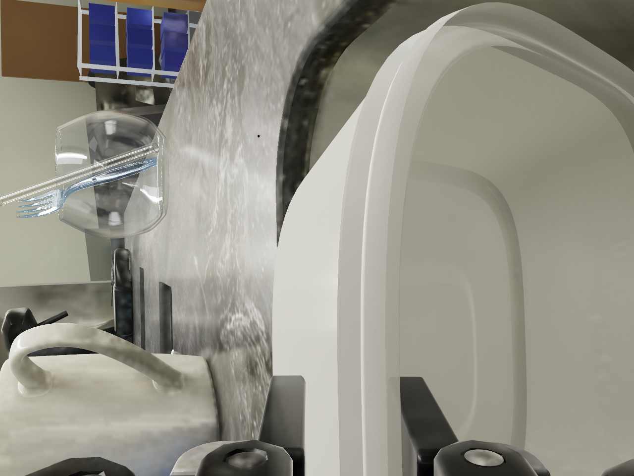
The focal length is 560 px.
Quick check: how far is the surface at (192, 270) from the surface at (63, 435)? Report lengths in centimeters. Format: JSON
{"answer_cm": 14.9}
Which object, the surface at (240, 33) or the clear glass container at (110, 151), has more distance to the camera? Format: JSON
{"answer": "clear glass container at (110, 151)"}
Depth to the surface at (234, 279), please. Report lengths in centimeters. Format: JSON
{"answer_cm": 27.0}
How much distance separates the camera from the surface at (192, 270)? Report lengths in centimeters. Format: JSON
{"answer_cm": 40.1}
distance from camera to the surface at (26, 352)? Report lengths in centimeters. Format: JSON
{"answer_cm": 27.0}
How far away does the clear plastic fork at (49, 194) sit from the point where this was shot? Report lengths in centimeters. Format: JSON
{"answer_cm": 58.1}
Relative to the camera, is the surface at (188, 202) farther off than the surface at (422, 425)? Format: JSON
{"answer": true}
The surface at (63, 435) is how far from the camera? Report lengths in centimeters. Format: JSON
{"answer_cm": 27.6}
